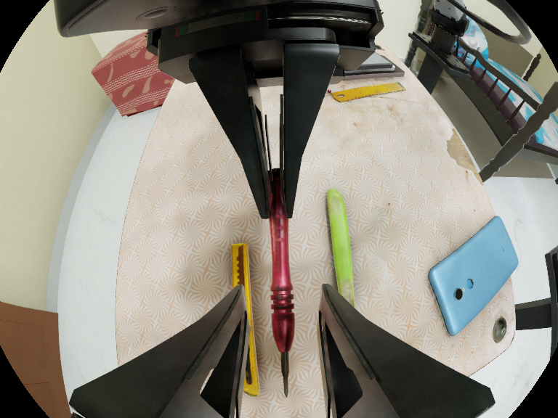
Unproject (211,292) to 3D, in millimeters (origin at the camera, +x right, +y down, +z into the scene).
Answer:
(-58, 71, 167)

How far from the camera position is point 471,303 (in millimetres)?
132

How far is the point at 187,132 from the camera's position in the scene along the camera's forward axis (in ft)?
0.81

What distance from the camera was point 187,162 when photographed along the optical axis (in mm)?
226

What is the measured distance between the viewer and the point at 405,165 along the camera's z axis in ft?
0.68

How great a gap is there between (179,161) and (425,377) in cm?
26.5

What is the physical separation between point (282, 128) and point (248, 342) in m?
0.09

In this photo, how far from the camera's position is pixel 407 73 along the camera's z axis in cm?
29.5

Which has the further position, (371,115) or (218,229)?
(371,115)

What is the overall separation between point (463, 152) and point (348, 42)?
0.25 metres

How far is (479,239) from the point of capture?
157 mm

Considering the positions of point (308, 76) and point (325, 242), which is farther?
point (325, 242)

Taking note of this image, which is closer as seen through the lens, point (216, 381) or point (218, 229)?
point (216, 381)

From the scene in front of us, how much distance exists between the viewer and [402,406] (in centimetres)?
2.2

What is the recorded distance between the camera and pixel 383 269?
0.17 metres

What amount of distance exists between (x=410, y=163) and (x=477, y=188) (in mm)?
111

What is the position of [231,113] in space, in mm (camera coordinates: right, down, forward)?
(-18, -36, 75)
